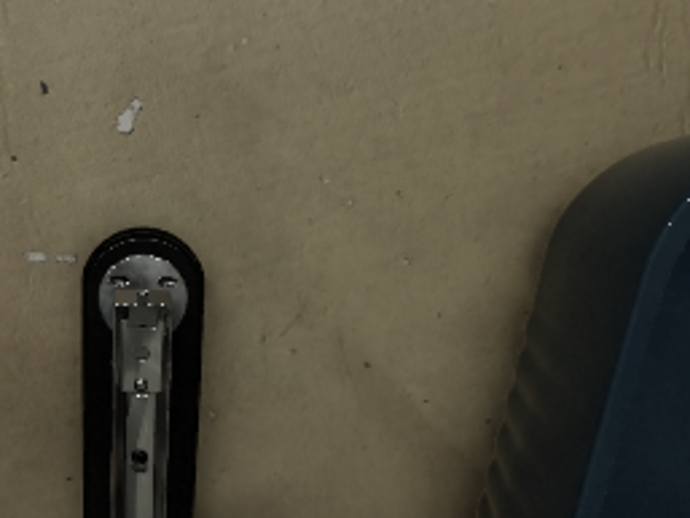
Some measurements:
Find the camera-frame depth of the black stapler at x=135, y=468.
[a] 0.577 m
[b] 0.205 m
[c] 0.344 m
[b]
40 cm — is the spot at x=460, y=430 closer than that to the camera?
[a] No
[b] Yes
[b]
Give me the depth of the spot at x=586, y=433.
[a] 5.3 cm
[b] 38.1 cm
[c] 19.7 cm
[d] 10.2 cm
[c]
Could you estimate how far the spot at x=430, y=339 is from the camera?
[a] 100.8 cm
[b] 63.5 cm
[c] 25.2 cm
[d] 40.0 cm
[c]
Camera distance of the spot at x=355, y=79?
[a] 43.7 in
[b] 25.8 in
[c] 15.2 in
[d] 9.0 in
[d]
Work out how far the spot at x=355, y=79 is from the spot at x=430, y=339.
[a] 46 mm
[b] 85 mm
[b]
